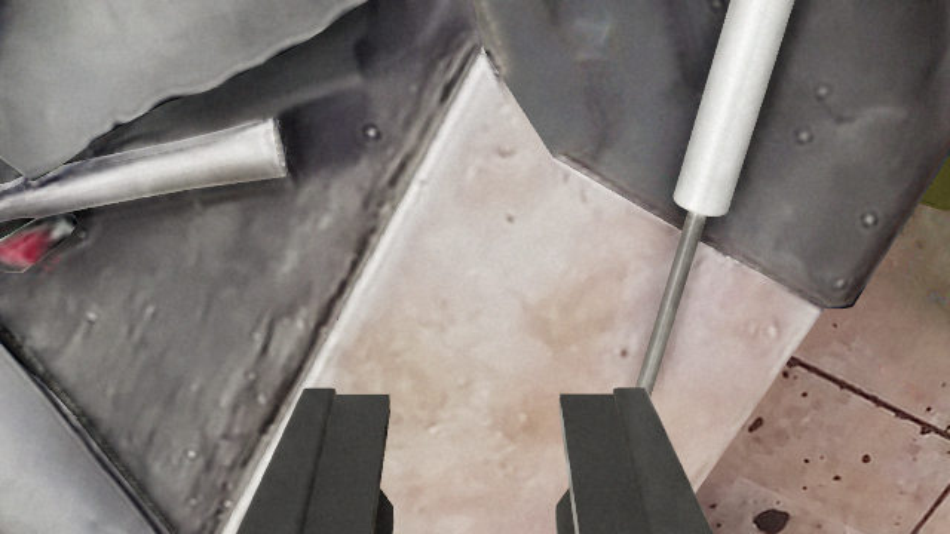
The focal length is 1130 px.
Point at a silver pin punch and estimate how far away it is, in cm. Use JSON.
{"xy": [744, 91], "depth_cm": 22.9}
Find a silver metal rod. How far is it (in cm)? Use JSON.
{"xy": [46, 196], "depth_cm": 23.5}
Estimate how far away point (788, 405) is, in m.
1.463
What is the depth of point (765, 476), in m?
1.504
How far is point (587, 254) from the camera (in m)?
0.257
